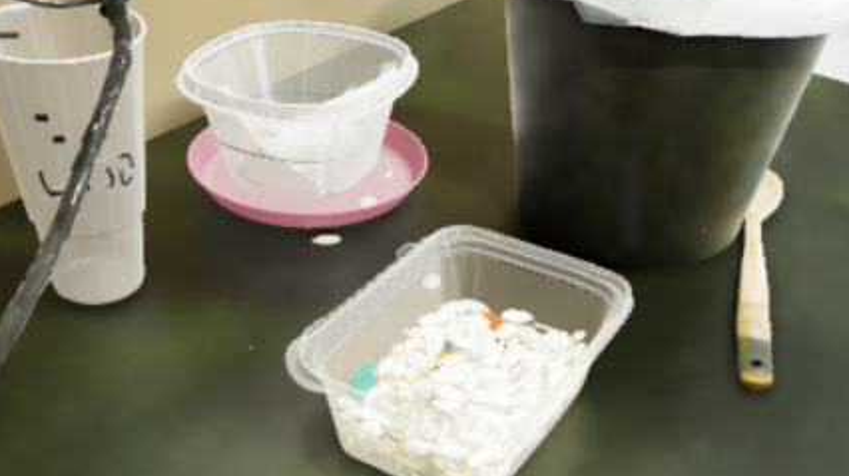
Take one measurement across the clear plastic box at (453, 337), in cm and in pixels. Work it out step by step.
Actual size ≈ 13.4 cm
Edges: (379, 276), (555, 423)
Apparent size = √((555 - 379)² + (423 - 276)²) = 229 px
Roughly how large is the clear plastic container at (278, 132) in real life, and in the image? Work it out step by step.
Actual size ≈ 15.4 cm
Edges: (179, 91), (388, 121)
Apparent size = √((388 - 179)² + (121 - 91)²) = 211 px
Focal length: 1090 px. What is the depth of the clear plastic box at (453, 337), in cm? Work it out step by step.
Distance from the camera = focal length · actual size / apparent size = 1090 · 13.4 / 229 = 63.8 cm
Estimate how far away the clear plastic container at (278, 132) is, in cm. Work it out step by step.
Distance from the camera = focal length · actual size / apparent size = 1090 · 15.4 / 211 = 79.6 cm
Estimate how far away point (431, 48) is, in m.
1.100
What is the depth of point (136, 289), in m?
0.733
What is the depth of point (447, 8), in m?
1.193
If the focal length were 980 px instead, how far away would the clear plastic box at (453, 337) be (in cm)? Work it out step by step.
Distance from the camera = focal length · actual size / apparent size = 980 · 13.4 / 229 = 57.3 cm
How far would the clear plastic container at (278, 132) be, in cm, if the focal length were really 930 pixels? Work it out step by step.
Distance from the camera = focal length · actual size / apparent size = 930 · 15.4 / 211 = 67.9 cm
